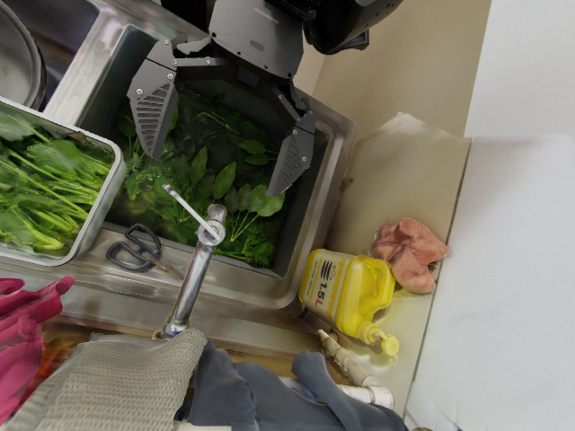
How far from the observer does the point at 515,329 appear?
24.6 cm

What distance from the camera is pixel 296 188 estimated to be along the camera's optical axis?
2.343 feet

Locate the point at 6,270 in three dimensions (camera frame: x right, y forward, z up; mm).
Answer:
(-387, 310, -76)

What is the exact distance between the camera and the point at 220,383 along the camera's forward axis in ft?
0.662

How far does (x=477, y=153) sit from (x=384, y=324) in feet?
1.041

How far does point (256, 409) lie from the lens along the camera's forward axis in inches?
7.57

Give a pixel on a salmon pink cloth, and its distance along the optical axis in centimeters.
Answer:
[410, 249], 34.9 centimeters

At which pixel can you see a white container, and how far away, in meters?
(87, 240), 0.388 meters

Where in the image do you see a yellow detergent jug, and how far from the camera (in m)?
[327,291], 0.451 m

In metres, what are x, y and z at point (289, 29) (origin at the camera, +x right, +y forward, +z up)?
(0.002, 0.201, 0.167)

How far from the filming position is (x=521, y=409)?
0.222m

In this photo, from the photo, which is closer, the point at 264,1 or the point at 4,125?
the point at 264,1

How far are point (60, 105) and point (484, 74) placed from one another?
0.769 meters

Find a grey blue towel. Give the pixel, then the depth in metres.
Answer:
(224,390), 0.194 metres

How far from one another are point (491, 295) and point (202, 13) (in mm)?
1020

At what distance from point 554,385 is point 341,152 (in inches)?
21.26

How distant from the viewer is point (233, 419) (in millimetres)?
169

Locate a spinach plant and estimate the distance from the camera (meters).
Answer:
(209, 189), 0.615 meters

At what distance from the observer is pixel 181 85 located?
0.598 metres

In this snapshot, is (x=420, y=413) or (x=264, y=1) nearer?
(x=264, y=1)

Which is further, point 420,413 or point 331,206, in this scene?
point 331,206

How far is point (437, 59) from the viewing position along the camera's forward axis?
0.515m
